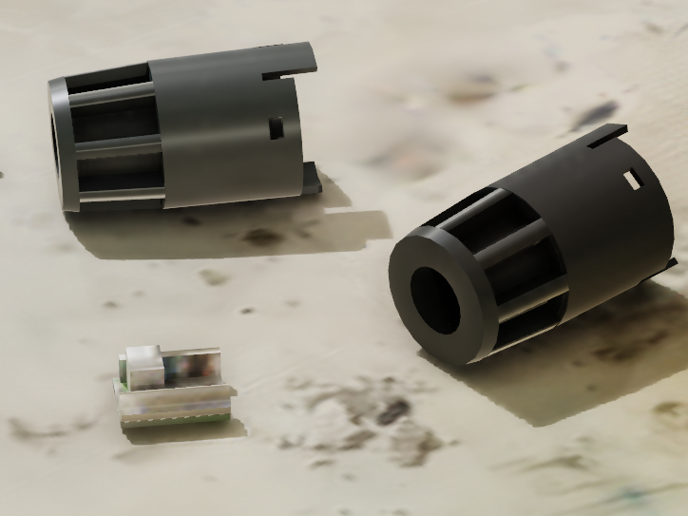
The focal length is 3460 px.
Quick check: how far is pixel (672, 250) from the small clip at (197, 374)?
7.6 cm
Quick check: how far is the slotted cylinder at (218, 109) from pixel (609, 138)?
6.3 cm
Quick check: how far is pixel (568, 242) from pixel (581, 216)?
0.5 cm
